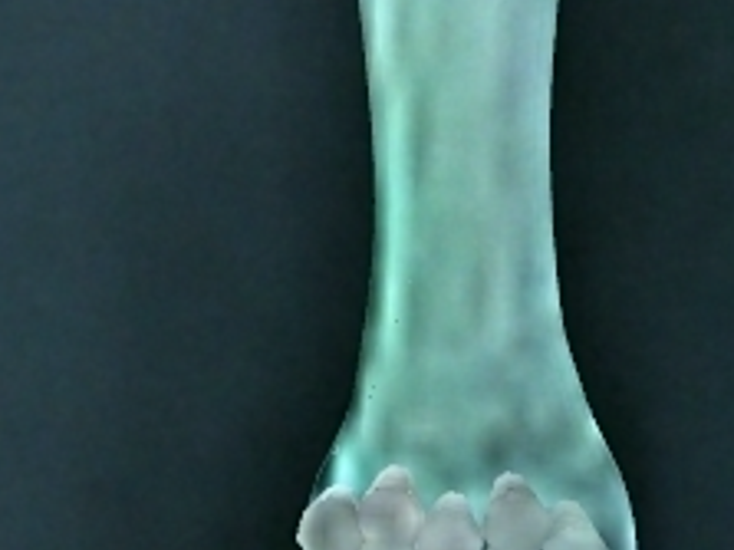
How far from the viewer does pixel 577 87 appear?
0.168 meters

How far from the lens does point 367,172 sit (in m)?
0.171

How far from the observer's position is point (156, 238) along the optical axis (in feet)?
0.571

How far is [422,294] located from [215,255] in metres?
0.024

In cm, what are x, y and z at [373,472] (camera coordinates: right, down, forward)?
(0.1, 2.0, 16.7)

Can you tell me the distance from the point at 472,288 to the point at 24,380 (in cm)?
5.1

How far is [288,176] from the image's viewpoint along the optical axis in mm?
172

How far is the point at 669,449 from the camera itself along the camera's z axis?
0.175 meters

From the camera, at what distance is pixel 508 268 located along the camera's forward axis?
16.2 centimetres

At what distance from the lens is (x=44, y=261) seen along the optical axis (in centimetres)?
17.5

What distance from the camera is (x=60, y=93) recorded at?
17.2cm

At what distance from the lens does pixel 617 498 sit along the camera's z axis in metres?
0.166

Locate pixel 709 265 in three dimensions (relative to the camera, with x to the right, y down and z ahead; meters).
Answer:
(0.036, -0.001, 0.171)

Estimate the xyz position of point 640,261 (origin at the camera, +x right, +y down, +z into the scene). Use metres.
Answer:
(0.029, -0.001, 0.171)
